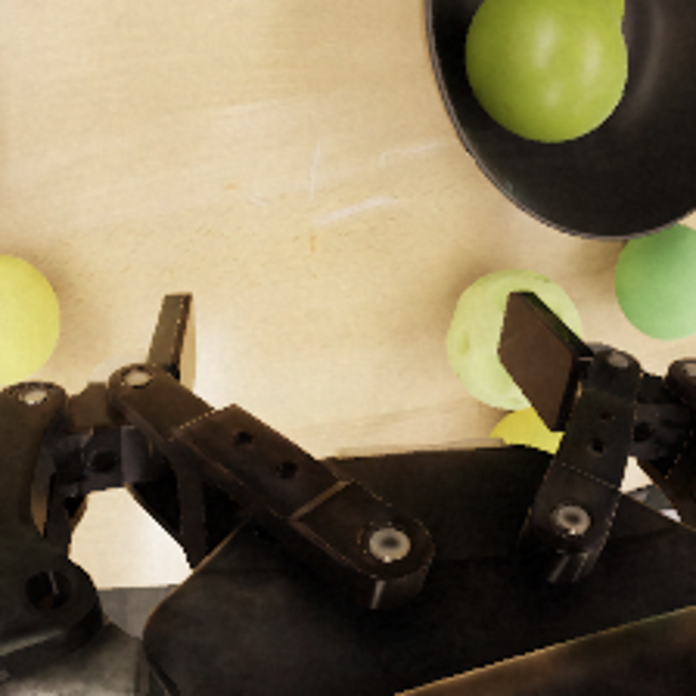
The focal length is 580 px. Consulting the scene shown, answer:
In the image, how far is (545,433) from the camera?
294 mm

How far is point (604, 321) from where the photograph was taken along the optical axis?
0.32m

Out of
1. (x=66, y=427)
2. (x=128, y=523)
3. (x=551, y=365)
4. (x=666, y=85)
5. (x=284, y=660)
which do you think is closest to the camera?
(x=284, y=660)

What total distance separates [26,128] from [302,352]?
0.17 metres

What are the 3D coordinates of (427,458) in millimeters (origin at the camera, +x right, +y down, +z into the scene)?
(13, 18, 92)

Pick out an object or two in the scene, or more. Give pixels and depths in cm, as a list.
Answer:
- green ball (654, 281): 25.5 cm
- green pear (551, 26): 17.2 cm

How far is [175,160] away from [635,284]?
0.22m

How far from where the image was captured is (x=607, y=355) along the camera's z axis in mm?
122

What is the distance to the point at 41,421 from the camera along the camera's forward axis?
86 millimetres

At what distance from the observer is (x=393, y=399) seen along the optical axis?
0.31 m

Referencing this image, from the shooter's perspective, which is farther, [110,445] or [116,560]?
[116,560]

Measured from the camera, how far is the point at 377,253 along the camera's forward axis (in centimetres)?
27.1

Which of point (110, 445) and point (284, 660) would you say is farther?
point (110, 445)

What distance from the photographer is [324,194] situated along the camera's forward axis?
0.25m

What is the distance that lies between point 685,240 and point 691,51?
92 millimetres

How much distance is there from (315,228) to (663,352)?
239 mm

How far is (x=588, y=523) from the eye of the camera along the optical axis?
2.87 inches

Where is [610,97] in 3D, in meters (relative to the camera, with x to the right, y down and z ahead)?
(0.100, -0.088, 0.188)
